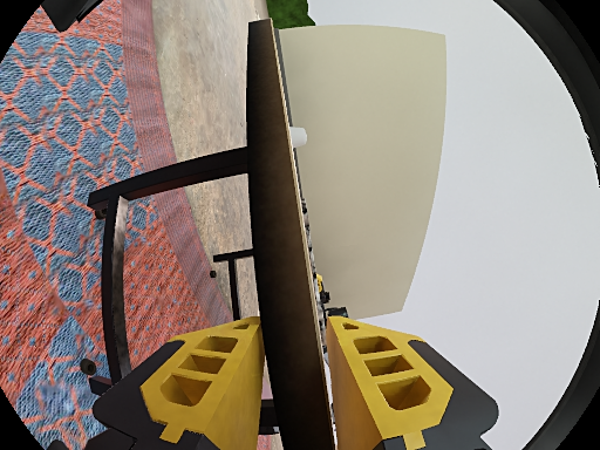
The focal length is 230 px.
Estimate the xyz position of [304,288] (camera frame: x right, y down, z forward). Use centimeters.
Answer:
(0.1, 2.2, 7.7)

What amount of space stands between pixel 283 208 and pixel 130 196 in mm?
248

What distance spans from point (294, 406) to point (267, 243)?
0.060m

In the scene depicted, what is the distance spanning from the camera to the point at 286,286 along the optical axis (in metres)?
0.078

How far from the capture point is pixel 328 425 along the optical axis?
61 millimetres

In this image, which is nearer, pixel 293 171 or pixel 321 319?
pixel 293 171

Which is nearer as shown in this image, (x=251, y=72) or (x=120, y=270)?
(x=251, y=72)

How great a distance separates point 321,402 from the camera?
0.212 feet

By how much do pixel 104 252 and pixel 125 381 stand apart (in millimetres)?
249

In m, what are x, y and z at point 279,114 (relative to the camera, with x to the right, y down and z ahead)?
(-0.010, -0.052, 0.101)

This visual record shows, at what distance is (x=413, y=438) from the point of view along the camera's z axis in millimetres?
24

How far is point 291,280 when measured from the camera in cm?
7.8

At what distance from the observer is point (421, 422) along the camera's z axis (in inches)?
1.06

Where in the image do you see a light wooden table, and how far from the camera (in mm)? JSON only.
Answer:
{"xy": [264, 164], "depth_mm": 93}

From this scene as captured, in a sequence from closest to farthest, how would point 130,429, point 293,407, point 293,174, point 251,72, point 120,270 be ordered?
point 130,429, point 293,407, point 293,174, point 251,72, point 120,270

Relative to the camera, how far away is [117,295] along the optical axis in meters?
0.196

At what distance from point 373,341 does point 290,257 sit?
0.040 metres

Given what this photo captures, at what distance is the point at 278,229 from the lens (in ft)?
0.276
